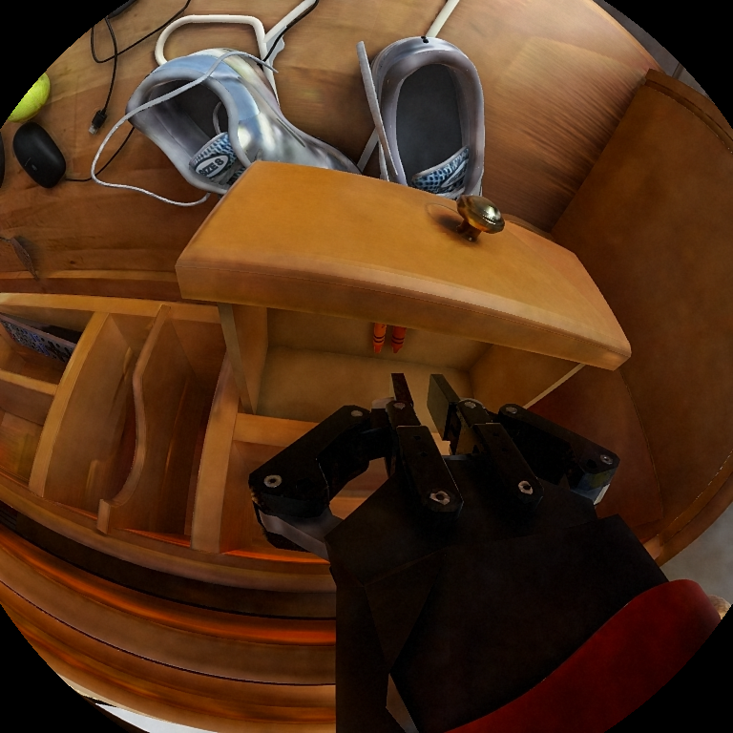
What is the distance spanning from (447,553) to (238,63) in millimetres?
302

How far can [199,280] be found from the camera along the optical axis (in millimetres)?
80

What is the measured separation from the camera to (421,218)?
113 millimetres

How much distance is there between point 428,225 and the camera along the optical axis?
0.110m

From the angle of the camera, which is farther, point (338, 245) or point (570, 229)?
point (570, 229)

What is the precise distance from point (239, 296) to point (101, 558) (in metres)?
0.218

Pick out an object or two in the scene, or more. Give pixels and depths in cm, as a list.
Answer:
- white hanger (265, 46): 13.6 cm

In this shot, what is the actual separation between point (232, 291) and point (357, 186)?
7.4 centimetres

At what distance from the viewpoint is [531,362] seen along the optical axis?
0.601 feet

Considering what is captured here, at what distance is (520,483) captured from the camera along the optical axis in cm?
7.2

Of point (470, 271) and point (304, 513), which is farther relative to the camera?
point (470, 271)

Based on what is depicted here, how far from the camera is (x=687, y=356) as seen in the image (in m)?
0.137

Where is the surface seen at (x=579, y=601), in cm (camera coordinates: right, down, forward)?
(2.9, 3.2, 2.4)

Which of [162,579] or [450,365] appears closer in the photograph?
[162,579]

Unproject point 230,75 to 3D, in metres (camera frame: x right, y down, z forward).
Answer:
(-0.095, -0.202, 0.123)

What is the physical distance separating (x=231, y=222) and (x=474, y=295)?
0.083 m

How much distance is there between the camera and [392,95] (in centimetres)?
13.0

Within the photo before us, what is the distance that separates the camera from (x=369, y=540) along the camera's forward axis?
64mm
